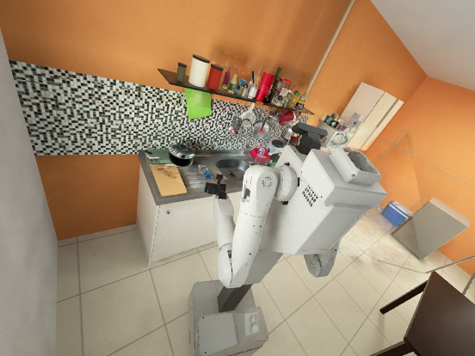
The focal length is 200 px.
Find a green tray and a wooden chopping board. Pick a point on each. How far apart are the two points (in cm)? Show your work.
Green tray: at (155, 155), depth ~ 156.9 cm
Wooden chopping board: at (165, 183), depth ~ 140.7 cm
Offset across the image ~ 27.0 cm
Depth offset = 156.9 - 140.7 = 16.2 cm
Total distance = sqrt(offset across the image**2 + depth offset**2) = sqrt(27.0**2 + 16.2**2) = 31.5 cm
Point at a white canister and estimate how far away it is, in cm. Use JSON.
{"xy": [200, 74], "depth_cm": 123.7}
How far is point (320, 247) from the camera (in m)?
0.777
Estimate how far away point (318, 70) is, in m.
2.083
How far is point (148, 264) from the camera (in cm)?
172.8
